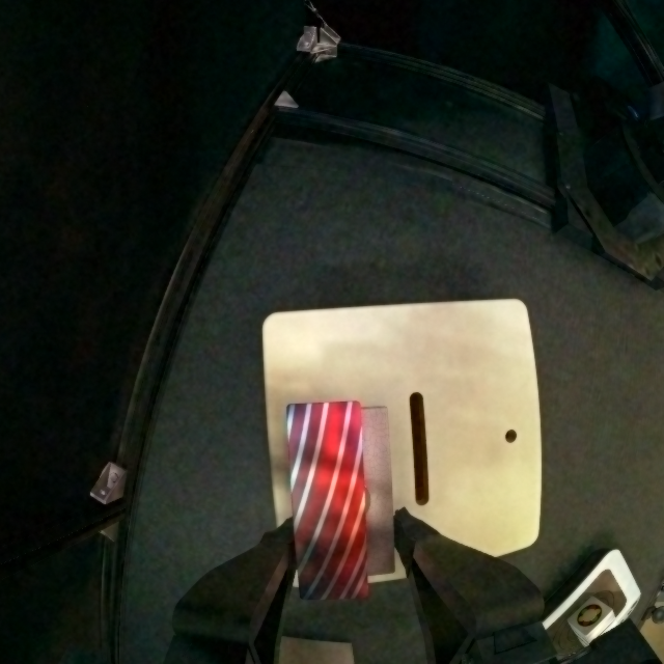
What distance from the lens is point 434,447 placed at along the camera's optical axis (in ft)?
0.51

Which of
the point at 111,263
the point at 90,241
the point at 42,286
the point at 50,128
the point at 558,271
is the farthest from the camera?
the point at 558,271

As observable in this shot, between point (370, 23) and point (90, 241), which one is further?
point (370, 23)

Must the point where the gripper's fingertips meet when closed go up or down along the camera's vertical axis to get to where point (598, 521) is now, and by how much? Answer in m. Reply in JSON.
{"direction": "down", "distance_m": 0.128}

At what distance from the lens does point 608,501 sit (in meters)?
0.24

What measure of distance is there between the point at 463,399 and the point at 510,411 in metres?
0.03

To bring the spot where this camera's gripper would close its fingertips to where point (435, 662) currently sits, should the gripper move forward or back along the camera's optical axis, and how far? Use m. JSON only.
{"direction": "back", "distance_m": 0.064}

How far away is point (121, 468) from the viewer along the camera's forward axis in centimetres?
23.2

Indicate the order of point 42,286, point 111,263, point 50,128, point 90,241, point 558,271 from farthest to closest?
1. point 558,271
2. point 111,263
3. point 90,241
4. point 42,286
5. point 50,128

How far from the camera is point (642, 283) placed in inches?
11.40

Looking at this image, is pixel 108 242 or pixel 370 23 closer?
pixel 108 242

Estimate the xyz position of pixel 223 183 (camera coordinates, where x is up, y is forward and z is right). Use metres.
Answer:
(0.147, 0.290, -0.107)

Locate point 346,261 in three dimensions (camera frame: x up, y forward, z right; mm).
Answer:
(62, 289, 13)

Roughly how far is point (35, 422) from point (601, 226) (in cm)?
50.9

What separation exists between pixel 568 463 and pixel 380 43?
0.57 metres

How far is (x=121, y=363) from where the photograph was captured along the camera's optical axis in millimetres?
229

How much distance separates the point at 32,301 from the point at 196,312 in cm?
15.9

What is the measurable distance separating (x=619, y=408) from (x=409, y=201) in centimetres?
32.8

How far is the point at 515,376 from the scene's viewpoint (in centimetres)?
16.1

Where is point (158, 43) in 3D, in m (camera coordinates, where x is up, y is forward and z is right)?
(0.187, 0.133, -0.112)

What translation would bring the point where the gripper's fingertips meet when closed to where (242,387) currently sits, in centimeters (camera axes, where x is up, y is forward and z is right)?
(3.6, 13.8, -8.3)

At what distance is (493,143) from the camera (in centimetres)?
32.2

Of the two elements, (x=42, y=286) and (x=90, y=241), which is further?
(x=90, y=241)

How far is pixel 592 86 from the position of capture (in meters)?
0.26

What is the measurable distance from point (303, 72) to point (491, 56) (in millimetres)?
269

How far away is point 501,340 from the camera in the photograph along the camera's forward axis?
16.4 cm

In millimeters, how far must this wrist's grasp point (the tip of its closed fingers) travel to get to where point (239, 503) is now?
160
